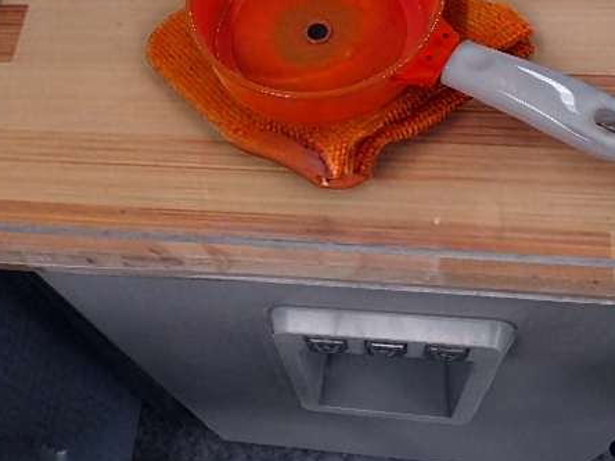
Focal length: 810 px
Checking pixel x=539, y=357 against pixel x=215, y=170, the farther from the camera turns out to be pixel x=539, y=357.
Measured in 3D, the distance from pixel x=274, y=212 to pixel x=539, y=357 is 20.5cm.
From the lens, pixel x=150, y=219 is about 28.6cm away.
From the viewpoint, pixel x=403, y=367 is farther than pixel x=227, y=118 by approximately 26.3cm.
As the crow flies, pixel x=410, y=103 to pixel x=227, y=118 is 6.6cm.
The distance between the lens and pixel x=274, y=212 is 28.3cm.
The camera sees pixel x=410, y=103 at a depth of 28.3cm.
